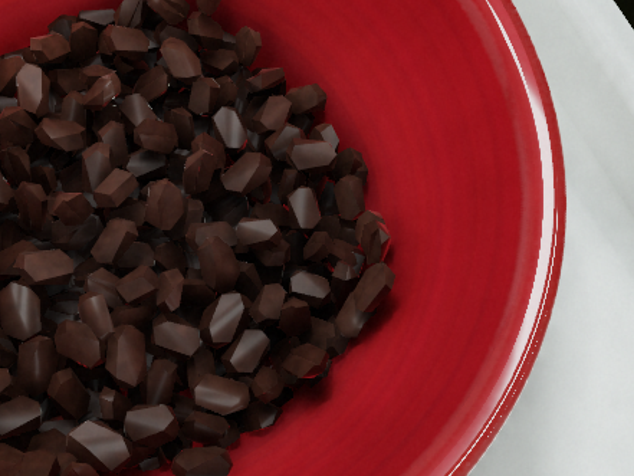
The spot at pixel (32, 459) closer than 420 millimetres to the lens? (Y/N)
Y

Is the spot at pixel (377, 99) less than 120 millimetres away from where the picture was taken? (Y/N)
N

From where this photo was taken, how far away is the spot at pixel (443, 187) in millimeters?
206

